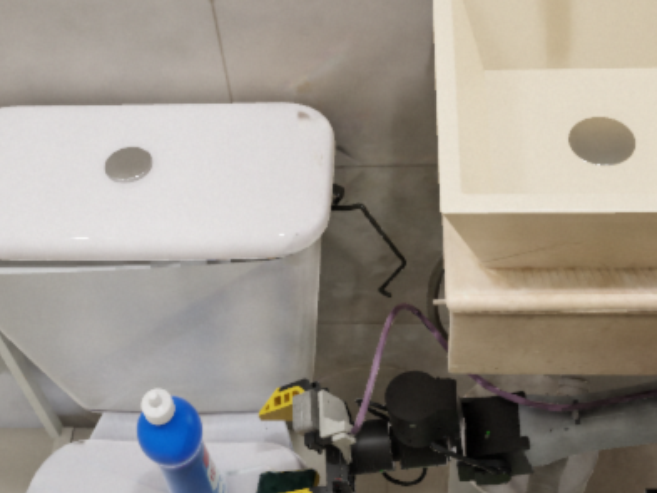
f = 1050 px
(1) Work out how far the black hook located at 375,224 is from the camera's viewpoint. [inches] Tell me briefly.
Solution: Estimated at 41.5 inches.
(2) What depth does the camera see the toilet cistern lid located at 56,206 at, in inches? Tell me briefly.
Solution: 40.5 inches or so.
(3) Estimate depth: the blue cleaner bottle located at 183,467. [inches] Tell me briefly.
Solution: Roughly 41.9 inches from the viewpoint.
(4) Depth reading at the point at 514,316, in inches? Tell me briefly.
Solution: Around 32.5 inches.
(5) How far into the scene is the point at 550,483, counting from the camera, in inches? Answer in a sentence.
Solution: It's roughly 47.3 inches from the lens.
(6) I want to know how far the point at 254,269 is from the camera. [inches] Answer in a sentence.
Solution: That's 40.4 inches.
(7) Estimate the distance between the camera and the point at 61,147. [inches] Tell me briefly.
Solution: 42.5 inches or so.
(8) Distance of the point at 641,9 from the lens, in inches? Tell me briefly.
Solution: About 35.4 inches.
